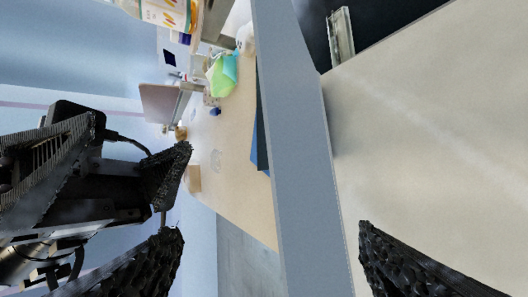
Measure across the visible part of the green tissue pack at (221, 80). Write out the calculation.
Real size ≈ 14.8 cm
Endpoints: (221, 55), (221, 97)
Size in pixels = 97 − 55 = 42 px
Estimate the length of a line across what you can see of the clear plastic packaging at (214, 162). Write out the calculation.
Real size ≈ 9.9 cm
Endpoints: (214, 172), (216, 149)
Size in pixels = √((216 − 214)² + (172 − 149)²) = 23 px
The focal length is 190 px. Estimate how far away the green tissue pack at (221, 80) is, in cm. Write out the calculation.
Distance = focal length × real size ÷ size in pixels = 190 × 14.8 ÷ 42 = 67.0 cm
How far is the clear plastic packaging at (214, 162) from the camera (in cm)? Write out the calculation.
Distance = focal length × real size ÷ size in pixels = 190 × 9.9 ÷ 23 = 81.8 cm
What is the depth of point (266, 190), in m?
0.450
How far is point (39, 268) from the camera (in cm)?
17.6
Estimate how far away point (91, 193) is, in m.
0.168
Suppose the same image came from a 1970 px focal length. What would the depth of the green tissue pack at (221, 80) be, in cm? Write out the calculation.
Distance = focal length × real size ÷ size in pixels = 1970 × 14.8 ÷ 42 = 694.2 cm
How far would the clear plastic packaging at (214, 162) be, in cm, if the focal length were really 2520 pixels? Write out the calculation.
Distance = focal length × real size ÷ size in pixels = 2520 × 9.9 ÷ 23 = 1084.7 cm
